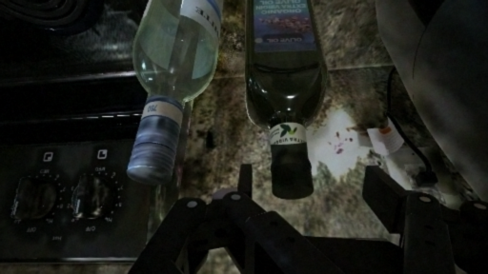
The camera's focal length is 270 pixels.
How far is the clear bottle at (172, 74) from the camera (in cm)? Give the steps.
Physical size ~ 6.5 cm
Edges: (135, 71), (212, 78)
Size in pixels = sqrt((212 - 135)**2 + (78 - 71)**2) = 77 px
Depth = focal length * physical size / size in pixels = 270 * 6.5 / 77 = 22.8 cm
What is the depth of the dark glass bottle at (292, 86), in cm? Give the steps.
Physical size ~ 6.9 cm
Edges: (245, 86), (326, 86)
Size in pixels = 326 - 245 = 81 px
Depth = focal length * physical size / size in pixels = 270 * 6.9 / 81 = 23.0 cm
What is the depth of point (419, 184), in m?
0.35
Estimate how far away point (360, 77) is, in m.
0.48
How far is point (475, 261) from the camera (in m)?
0.11
